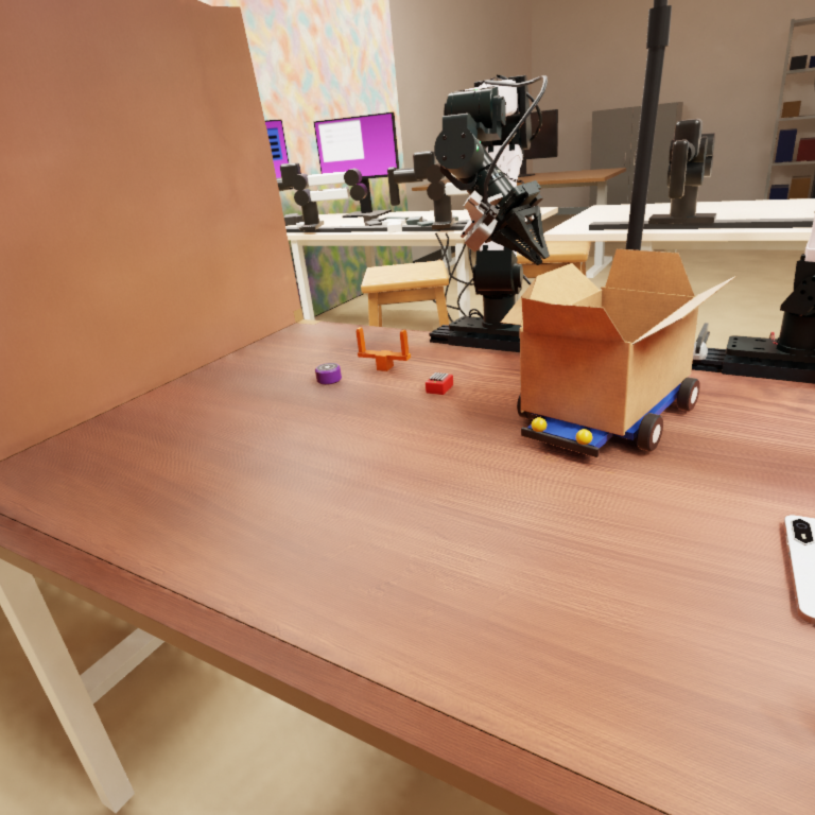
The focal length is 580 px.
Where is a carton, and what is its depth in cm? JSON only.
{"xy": [565, 329], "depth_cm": 70.8}
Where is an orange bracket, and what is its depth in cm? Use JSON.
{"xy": [380, 358], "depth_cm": 108.0}
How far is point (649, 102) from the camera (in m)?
0.901
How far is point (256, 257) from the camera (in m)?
1.305
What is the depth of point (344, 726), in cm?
45.4
